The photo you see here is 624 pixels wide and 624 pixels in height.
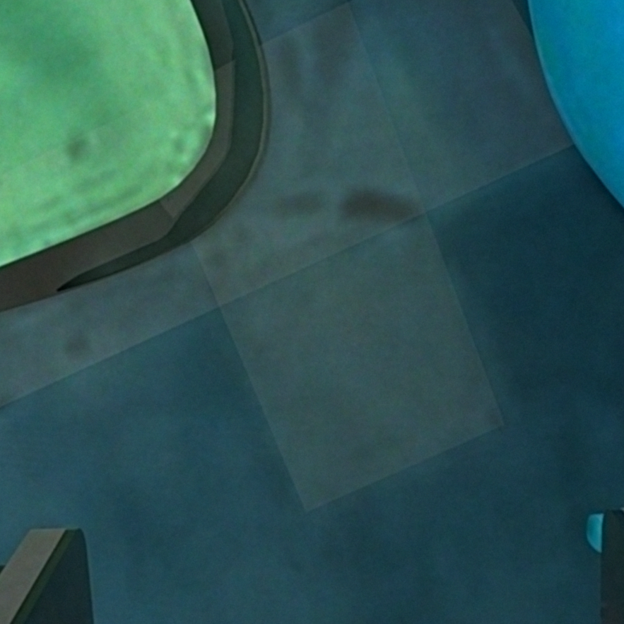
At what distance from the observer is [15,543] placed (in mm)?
253

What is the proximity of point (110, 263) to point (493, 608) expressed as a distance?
0.402 ft

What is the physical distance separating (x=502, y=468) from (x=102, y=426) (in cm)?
9.4

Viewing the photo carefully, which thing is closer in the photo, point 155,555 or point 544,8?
point 544,8

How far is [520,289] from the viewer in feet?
0.802

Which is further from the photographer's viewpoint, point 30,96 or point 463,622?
point 463,622

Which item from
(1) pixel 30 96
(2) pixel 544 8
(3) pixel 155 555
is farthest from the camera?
(3) pixel 155 555

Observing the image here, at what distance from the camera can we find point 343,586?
0.256m

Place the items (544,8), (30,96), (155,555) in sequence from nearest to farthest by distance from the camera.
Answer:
1. (544,8)
2. (30,96)
3. (155,555)

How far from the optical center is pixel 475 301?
9.63 inches

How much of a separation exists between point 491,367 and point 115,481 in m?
0.092

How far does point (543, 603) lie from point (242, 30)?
150 mm

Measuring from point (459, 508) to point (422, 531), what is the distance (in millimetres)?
10

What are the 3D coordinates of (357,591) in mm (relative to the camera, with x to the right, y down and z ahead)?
(11, 67, 256)

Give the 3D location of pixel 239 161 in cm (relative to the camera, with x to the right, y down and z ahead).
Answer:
(-1.6, -3.3, 23.4)

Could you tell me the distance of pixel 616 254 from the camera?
0.243 meters

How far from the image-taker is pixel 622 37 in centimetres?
18.0

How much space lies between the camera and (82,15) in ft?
0.751

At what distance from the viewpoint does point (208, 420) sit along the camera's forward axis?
0.248 metres

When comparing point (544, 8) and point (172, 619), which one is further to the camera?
point (172, 619)

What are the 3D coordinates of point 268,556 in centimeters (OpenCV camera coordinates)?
(-1.0, 5.8, 25.4)

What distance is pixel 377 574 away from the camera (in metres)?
0.255

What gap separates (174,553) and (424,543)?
6.0 cm
